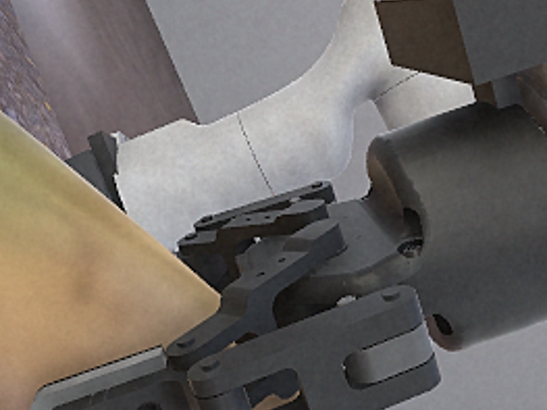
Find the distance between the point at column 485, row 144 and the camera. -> about 224 mm
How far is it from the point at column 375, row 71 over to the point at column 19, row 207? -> about 589 mm
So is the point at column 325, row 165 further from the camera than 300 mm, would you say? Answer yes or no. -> yes
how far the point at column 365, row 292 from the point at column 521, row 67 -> about 73 mm
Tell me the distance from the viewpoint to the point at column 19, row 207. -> about 218 mm
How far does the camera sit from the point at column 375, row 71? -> about 762 mm
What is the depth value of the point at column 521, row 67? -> about 196 mm
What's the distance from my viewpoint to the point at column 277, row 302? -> about 225 mm
